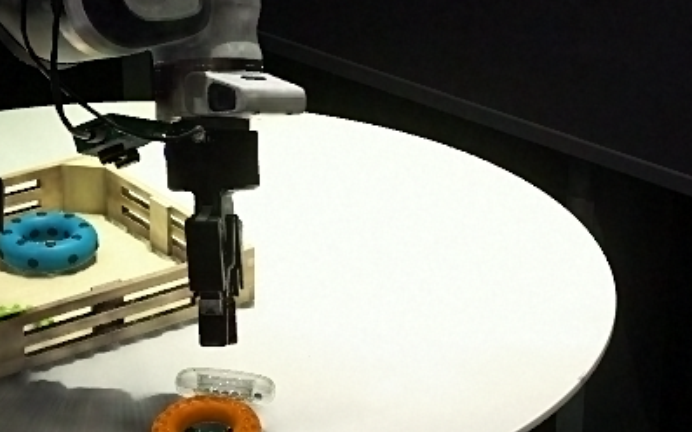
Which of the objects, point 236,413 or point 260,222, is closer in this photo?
point 236,413

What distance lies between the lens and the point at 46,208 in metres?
2.47

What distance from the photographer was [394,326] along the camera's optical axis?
7.411ft

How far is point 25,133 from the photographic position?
2683mm

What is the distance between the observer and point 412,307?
229.5 cm

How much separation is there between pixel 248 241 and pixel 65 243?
184 millimetres

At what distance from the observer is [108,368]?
7.156 feet

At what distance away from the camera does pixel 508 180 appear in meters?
2.57

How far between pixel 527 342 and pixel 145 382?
0.34 m

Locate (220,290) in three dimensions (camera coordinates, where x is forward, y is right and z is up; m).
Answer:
(1.998, -0.099, -0.058)

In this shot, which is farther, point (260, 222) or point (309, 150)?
point (309, 150)

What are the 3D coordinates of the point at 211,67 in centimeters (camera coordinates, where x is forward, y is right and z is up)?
(201.2, -10.6, 11.8)

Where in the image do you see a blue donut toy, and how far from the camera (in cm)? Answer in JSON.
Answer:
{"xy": [16, 248], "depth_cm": 234.5}

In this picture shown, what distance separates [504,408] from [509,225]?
1.250ft

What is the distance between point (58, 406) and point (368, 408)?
0.26m

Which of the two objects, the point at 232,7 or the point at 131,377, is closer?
the point at 232,7

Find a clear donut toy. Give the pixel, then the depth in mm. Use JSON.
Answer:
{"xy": [222, 382], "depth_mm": 2045}

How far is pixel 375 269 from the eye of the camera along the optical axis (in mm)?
2371

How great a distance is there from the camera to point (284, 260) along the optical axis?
2.39 m
